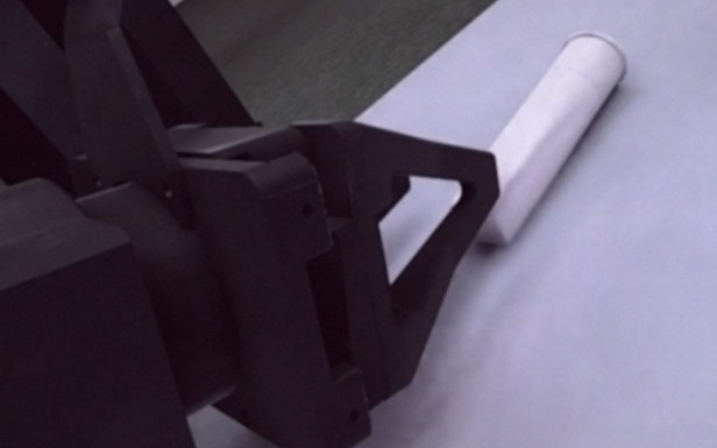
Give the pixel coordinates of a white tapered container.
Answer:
(594, 76)

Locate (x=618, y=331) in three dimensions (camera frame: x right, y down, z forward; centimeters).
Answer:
(6.9, 2.9, 18.5)

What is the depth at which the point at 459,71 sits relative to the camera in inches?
13.66

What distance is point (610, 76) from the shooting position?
25.4 centimetres

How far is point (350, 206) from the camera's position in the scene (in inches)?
5.94

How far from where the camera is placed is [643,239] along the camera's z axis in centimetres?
20.5

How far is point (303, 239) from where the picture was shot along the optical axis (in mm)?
128

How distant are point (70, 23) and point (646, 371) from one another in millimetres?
159

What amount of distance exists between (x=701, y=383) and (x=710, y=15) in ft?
0.562

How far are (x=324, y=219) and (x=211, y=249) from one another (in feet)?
0.093

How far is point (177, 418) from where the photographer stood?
129 millimetres

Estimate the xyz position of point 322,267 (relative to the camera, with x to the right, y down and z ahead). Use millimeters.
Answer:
(-8, 10, 155)

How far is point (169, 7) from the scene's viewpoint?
460mm

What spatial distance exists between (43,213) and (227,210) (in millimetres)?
35

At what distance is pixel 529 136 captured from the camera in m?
0.237
